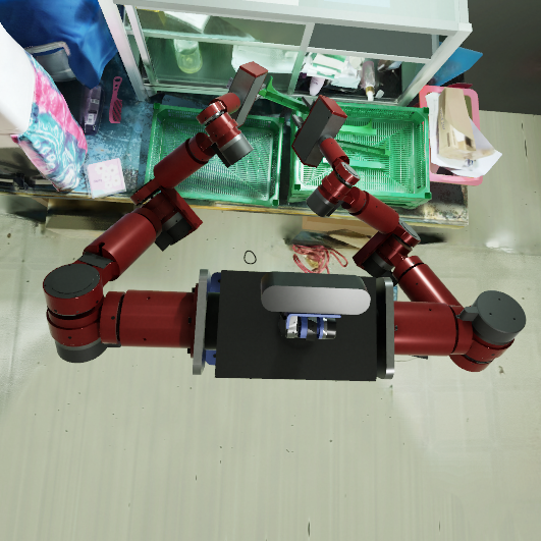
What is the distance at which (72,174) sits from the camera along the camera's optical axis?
1385mm

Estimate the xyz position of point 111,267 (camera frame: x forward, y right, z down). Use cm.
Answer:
(93.0, -30.3, -0.7)

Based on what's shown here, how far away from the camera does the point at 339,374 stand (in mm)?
857

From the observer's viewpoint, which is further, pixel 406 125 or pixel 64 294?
pixel 406 125

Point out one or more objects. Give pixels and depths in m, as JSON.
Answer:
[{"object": "patterned fabric", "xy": [57, 154], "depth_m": 1.221}, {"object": "white paper sheets", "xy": [453, 164], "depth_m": 1.466}, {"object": "green tray", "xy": [279, 123], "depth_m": 1.498}]

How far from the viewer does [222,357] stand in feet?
2.763

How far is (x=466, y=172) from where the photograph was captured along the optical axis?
1.462 m

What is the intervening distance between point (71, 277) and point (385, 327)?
0.576 m

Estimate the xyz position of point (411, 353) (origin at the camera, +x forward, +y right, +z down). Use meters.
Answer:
(0.960, 0.277, 0.160)

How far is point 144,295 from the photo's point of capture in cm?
91.6

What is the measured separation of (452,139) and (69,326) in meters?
1.142

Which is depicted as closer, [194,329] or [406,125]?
[194,329]

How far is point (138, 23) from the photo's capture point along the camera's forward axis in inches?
43.52

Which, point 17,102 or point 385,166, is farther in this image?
point 385,166

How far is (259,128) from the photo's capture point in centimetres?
155.0

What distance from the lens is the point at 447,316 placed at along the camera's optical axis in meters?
0.951

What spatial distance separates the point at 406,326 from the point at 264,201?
68.4 centimetres

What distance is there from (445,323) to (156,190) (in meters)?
0.677
